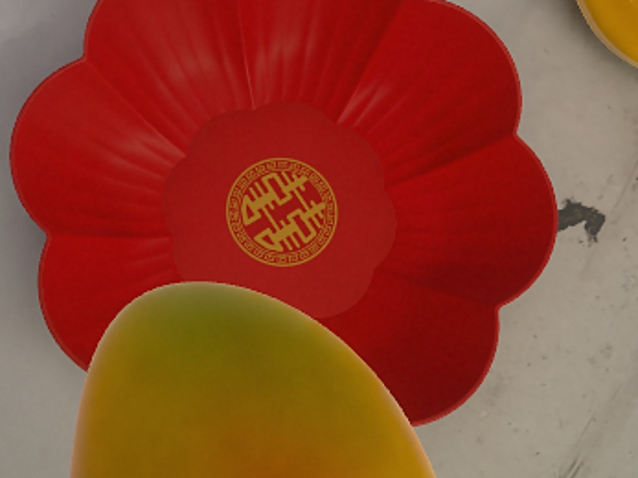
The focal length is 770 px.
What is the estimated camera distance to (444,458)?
15.45 inches

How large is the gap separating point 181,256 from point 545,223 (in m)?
0.180

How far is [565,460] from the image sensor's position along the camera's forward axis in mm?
402

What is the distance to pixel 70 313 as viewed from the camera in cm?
34.2

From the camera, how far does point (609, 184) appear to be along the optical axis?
0.444 m

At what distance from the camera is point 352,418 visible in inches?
2.98

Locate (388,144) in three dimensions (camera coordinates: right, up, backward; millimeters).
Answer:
(37, 50, -425)

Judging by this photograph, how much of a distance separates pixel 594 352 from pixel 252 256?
19.0 cm

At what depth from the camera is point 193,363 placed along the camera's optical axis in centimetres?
7.7

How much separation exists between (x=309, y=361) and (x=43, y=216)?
0.295 m

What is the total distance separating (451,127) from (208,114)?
0.127 metres

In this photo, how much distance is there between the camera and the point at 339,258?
407 millimetres

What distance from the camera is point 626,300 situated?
42.9cm

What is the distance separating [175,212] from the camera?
400mm

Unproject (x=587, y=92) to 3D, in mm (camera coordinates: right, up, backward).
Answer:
(150, 81, -456)

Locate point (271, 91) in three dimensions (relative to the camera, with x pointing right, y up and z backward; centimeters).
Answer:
(-2.6, 7.8, -42.3)
